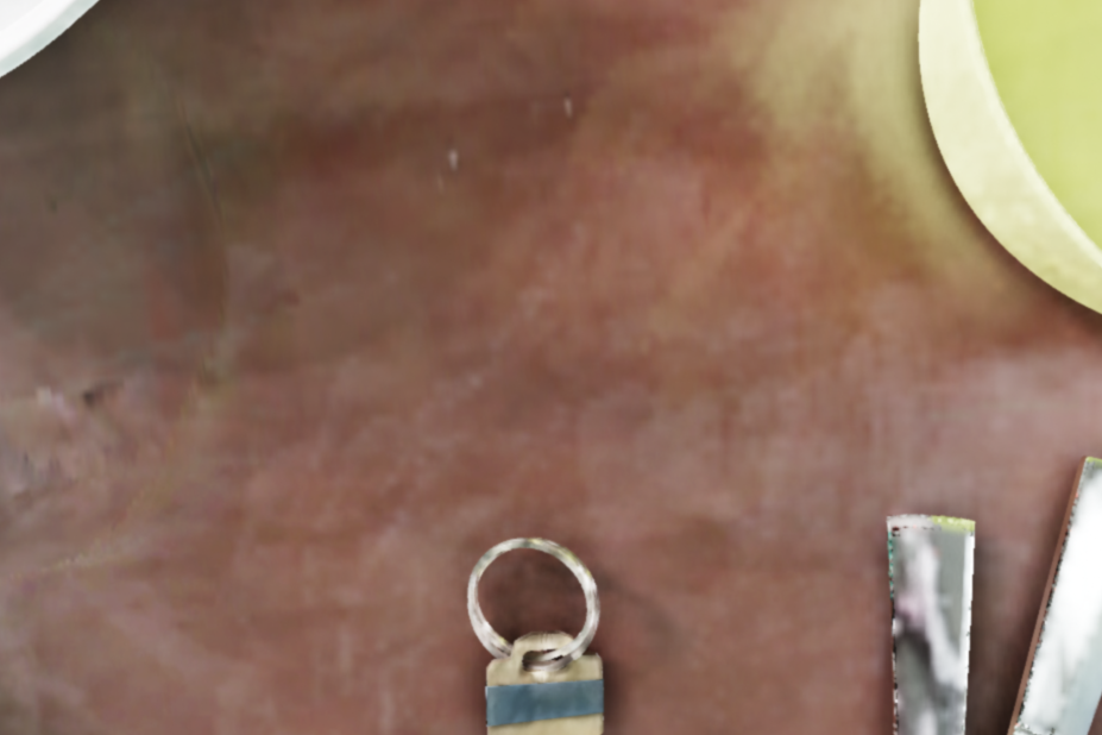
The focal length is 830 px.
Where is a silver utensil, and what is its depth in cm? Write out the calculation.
Location: (924, 718)
Edges: (893, 730), (964, 730)
Span in the image = 964 − 893 = 71 px
True span ≈ 1.2 cm
Depth = focal length × true span / span in the image = 830 × 1.2 / 71 = 14.0 cm
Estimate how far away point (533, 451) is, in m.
0.154
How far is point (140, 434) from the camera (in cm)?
15.4
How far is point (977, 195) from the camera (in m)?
0.133
